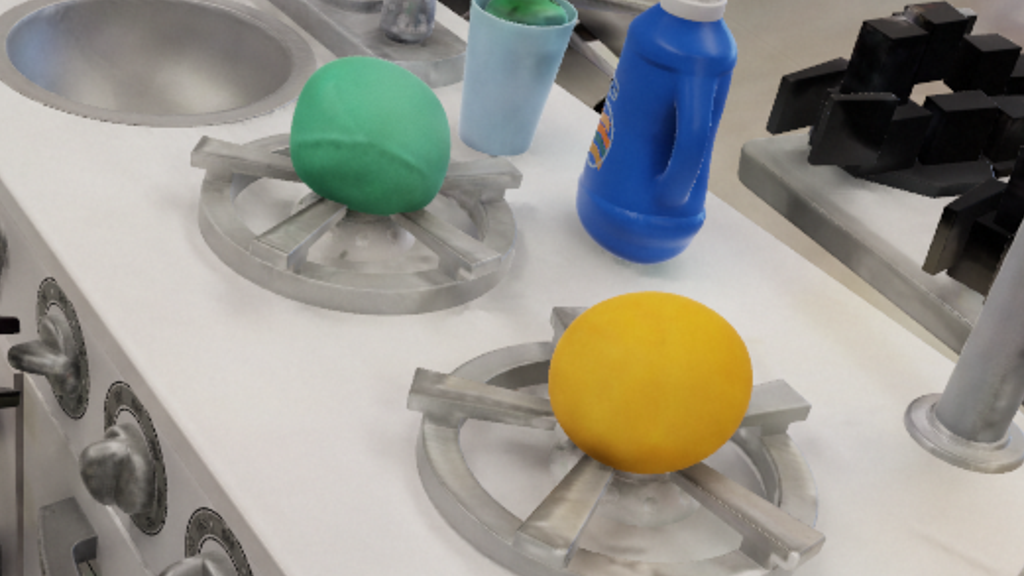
Operator: 0.9in: is the blue detergent bottle @ x=661, y=89 wider than that? Yes or no?
Robot: Yes
Operator: how wide the green ball @ x=398, y=124 is (inches)? Reply in plain English.
Robot: It measures about 2.5in.
Operator: If you stretched a string from the sink basin @ x=207, y=65 straight to the oven knob @ x=48, y=354, how long would it be (inches)? Reply in plain English.
Robot: ~10.5in
Operator: what length is the blue detergent bottle @ x=661, y=89
I need it in inches. Reply in plain English.
Robot: Roughly 3.9in.
Operator: Which sits further from the lens, the sink basin @ x=207, y=65 or the green ball @ x=398, y=124? Reply in plain English.
Robot: Farther: the sink basin
